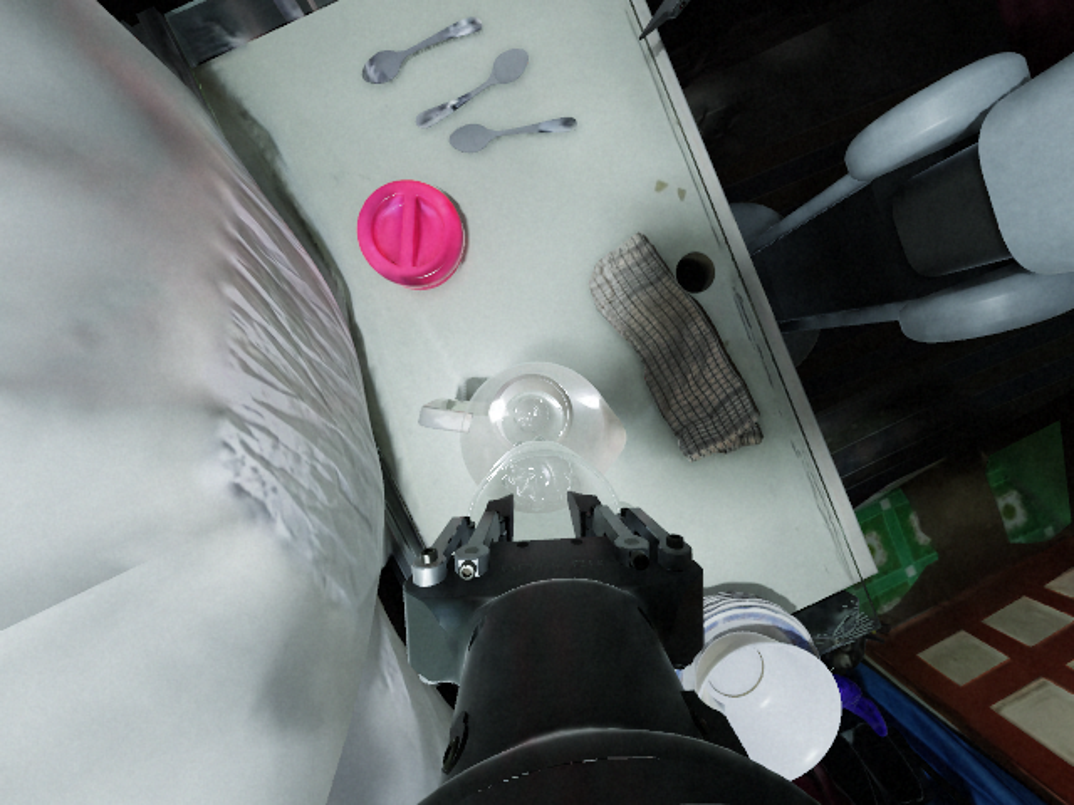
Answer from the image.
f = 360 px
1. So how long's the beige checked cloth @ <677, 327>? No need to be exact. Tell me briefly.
That's around 0.35 m.
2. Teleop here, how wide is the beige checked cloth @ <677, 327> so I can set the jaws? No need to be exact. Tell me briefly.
Maybe 0.12 m.
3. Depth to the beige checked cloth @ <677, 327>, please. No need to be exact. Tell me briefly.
It's about 0.54 m away.
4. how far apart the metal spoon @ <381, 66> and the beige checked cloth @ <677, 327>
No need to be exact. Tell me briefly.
About 0.55 m, straight-line.
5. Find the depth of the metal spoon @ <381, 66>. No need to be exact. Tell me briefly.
Close to 0.50 m.
